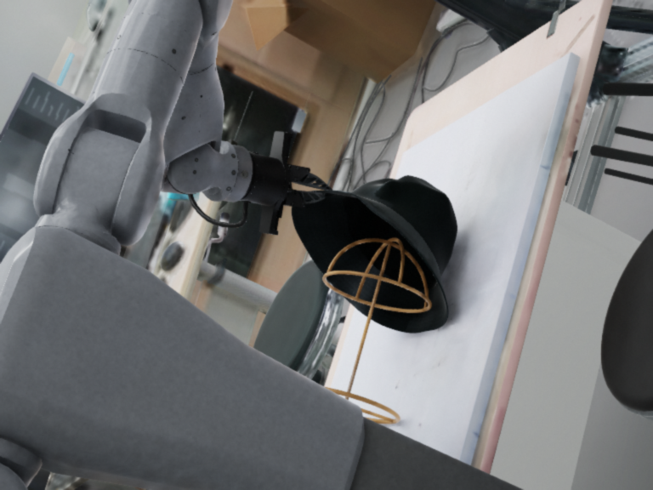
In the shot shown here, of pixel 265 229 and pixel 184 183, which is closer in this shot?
pixel 184 183

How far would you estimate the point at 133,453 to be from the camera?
1625 millimetres

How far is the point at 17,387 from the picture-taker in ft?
5.175

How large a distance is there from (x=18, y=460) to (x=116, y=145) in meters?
0.353

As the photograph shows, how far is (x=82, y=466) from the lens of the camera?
5.330 ft

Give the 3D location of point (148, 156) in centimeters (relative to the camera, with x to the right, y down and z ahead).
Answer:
(-19.0, -9.4, 171.5)

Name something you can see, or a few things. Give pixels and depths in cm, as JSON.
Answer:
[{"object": "gold wire hat stand", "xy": [404, 252], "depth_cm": 231.1}]

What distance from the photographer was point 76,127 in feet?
5.650

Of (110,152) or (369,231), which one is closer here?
(110,152)

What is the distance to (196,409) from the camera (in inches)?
65.34

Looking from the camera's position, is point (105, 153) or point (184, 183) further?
point (184, 183)

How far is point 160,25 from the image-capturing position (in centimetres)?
179.1

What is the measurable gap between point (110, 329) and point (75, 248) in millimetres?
91

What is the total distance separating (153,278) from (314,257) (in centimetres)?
78.5

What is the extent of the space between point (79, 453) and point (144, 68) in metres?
0.435

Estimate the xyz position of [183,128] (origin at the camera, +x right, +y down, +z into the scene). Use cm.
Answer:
(-17.9, -14.6, 201.4)

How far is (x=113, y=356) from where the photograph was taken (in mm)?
1630

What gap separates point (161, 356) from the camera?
65.11 inches
